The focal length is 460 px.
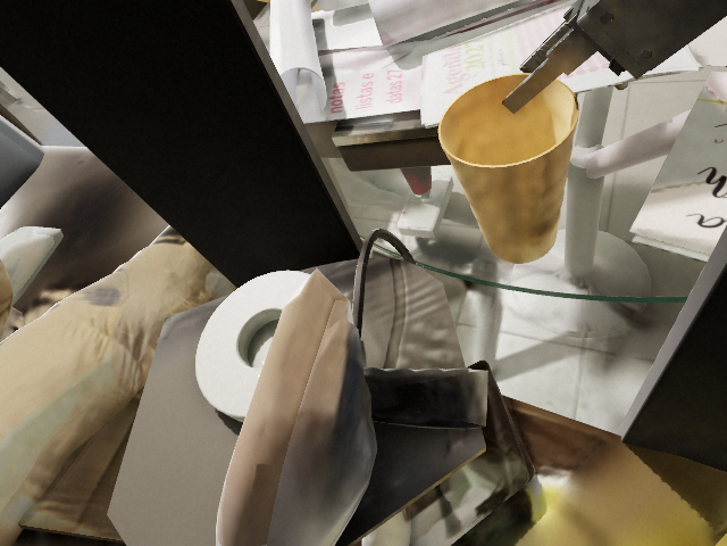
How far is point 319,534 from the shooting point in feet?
0.424

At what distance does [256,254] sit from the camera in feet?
0.904

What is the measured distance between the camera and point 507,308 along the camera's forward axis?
117.8 cm

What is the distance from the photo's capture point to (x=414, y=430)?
18.6cm

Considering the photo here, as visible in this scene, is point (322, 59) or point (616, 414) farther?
point (616, 414)

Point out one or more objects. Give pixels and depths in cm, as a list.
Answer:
- dark rectangular strip [392,400]: 16.3 cm
- pale orange cup [494,158]: 38.4 cm

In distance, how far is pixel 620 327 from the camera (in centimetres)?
105.6

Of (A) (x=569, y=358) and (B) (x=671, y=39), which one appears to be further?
(A) (x=569, y=358)

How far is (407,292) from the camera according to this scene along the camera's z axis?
226 mm

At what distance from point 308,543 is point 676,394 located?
0.199 m

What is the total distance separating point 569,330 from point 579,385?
12.7 centimetres

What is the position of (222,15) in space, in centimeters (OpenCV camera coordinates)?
(-4.4, -7.9, 14.2)

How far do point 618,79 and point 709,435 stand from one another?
26.4 cm

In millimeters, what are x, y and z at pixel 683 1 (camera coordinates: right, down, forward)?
(135, -115, 194)

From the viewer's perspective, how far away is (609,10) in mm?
209

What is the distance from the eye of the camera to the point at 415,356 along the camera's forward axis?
0.668 feet

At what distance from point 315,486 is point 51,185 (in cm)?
156.1

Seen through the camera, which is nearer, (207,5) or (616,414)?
(207,5)
